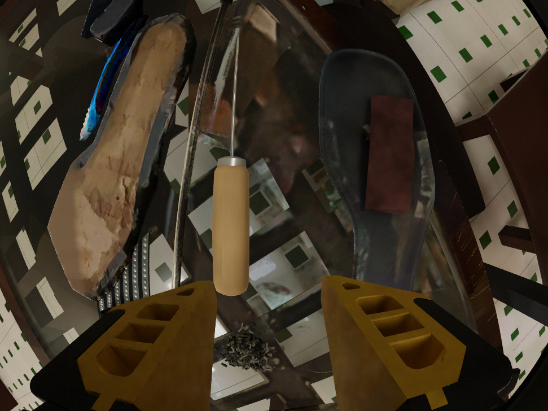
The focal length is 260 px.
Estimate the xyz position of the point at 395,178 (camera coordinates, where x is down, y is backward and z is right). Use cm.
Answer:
(-1.7, -15.3, 7.6)

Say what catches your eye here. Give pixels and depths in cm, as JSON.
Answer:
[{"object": "red brown sandpaper", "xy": [382, 189], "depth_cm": 15.4}, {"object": "tan insole", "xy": [97, 225], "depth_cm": 16.3}, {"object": "awl", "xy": [223, 245], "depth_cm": 14.9}]

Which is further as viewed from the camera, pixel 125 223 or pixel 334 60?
pixel 125 223

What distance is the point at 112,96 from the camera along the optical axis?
16.0cm

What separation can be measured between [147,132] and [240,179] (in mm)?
77

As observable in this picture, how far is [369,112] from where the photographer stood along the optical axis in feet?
0.506

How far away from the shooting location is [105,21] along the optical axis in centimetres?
15.0

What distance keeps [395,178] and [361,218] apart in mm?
33

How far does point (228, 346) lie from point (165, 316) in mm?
120

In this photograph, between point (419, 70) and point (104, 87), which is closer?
point (104, 87)

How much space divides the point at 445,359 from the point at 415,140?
6.09 inches

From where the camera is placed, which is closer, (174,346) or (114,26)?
(174,346)

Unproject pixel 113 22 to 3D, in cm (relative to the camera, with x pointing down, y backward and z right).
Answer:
(-15.3, -15.4, -13.4)

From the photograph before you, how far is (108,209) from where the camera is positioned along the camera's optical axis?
0.533ft

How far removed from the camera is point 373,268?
0.512 feet

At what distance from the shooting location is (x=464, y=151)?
351 mm

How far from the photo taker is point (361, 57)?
0.462ft

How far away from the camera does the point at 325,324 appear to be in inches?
3.54
